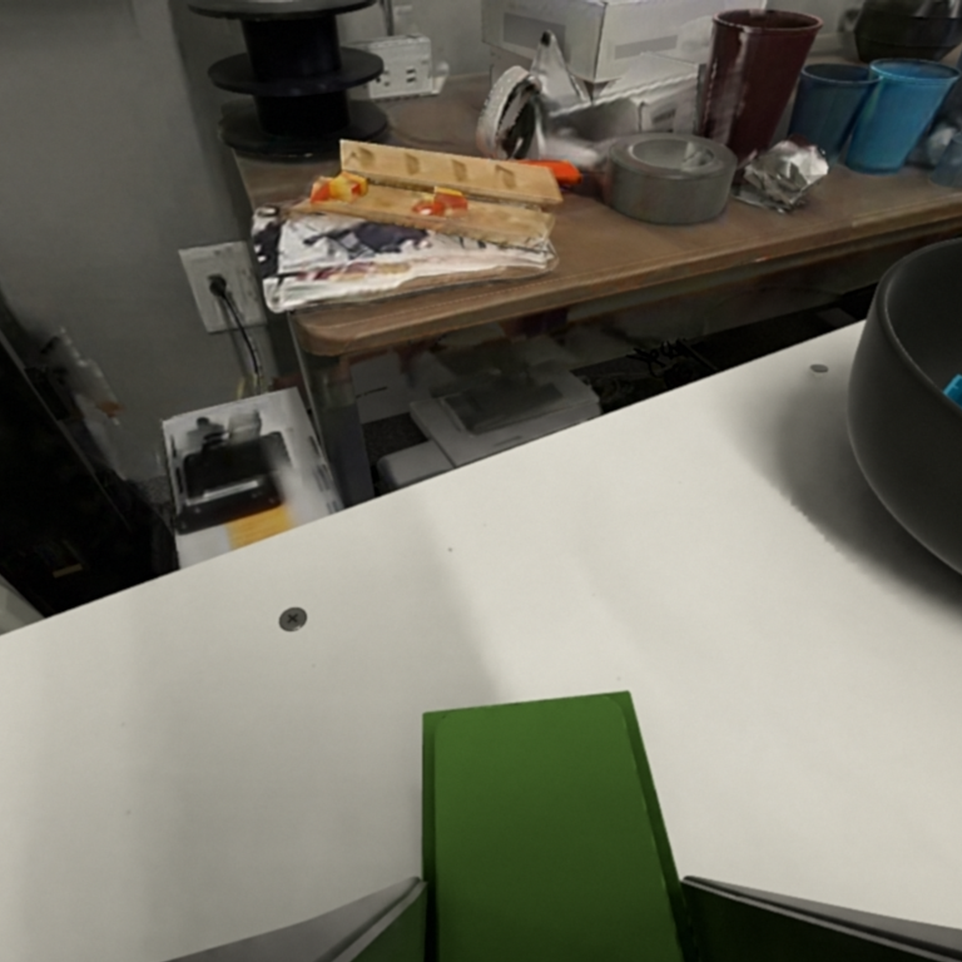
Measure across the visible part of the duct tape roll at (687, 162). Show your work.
Real span ≈ 11.3 cm
Opposite edges: (606, 169), (730, 187)
Span in the image = √((730 - 606)² + (187 - 169)²) = 125 px
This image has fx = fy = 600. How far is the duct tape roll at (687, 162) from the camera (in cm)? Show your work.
Depth = focal length × real span / span in the image = 600 × 11.3 / 125 = 54.2 cm
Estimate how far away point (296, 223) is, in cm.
51.4
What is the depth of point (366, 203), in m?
0.523
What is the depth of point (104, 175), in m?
0.849
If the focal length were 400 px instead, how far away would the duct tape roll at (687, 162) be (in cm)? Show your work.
Depth = focal length × real span / span in the image = 400 × 11.3 / 125 = 36.2 cm
